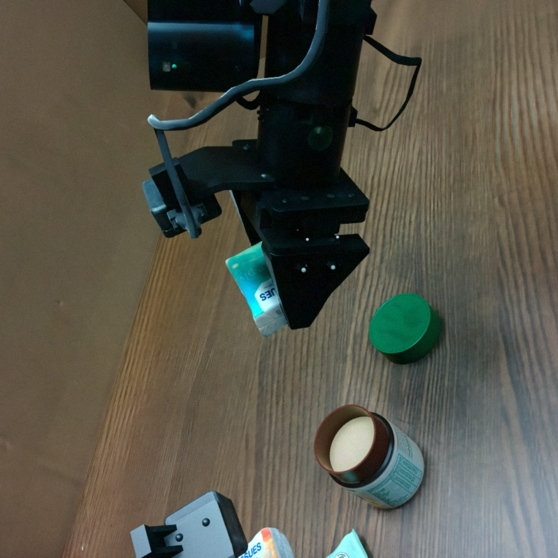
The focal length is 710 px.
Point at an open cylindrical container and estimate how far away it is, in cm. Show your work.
Location: (353, 462)
Edge pixels: (320, 424), (417, 488)
Apparent size = sqrt((417 - 320)^2 + (488 - 424)^2) = 116 px
Real size: about 9.8 cm
Distance = focal length * real size / apparent size = 710 * 9.8 / 116 = 60.0 cm
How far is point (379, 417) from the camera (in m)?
0.593
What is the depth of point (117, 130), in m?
1.060
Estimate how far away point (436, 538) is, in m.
0.574
